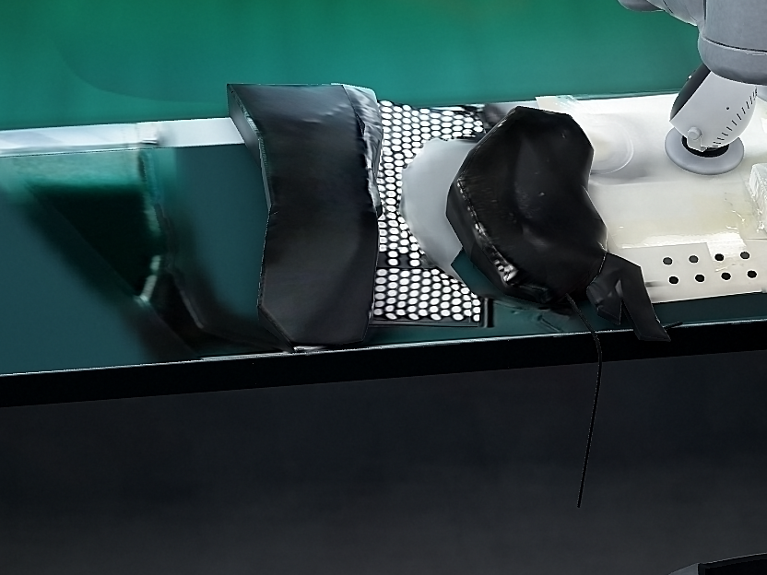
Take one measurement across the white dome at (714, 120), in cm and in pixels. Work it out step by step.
True size ≈ 9.0 cm
Opposite edges: (671, 111), (745, 128)
Apparent size = √((745 − 671)² + (128 − 111)²) = 76 px
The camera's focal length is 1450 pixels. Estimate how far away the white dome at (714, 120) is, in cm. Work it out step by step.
Depth = focal length × true size / apparent size = 1450 × 9.0 / 76 = 171.7 cm
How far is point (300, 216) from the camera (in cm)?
157.2
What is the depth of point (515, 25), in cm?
191.4
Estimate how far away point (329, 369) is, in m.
1.532
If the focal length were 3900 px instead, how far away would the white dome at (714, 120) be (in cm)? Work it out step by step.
Depth = focal length × true size / apparent size = 3900 × 9.0 / 76 = 461.8 cm
